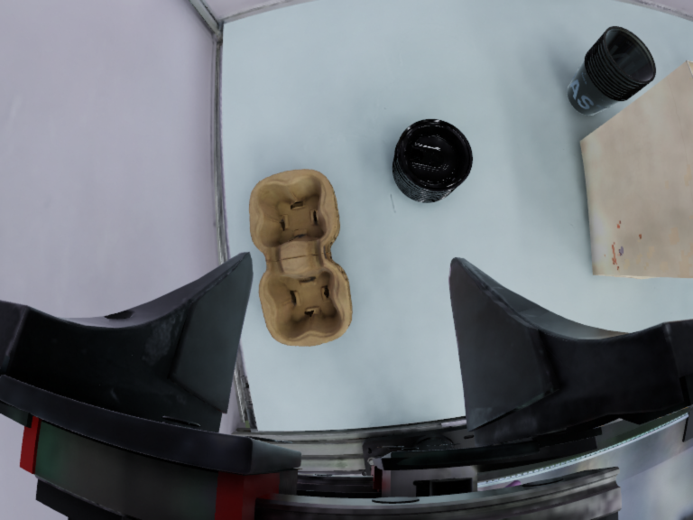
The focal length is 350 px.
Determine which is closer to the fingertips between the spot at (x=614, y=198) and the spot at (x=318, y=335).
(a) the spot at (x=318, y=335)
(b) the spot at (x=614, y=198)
(a)
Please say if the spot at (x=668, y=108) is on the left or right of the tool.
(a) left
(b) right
(b)
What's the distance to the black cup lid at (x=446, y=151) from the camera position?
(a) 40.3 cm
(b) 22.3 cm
(a)
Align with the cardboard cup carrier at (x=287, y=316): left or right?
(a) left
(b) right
(a)
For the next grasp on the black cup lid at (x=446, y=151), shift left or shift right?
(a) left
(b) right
(b)
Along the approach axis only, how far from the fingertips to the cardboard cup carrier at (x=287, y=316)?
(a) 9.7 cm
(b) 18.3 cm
(a)
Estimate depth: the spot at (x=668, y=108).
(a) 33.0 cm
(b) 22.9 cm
(b)
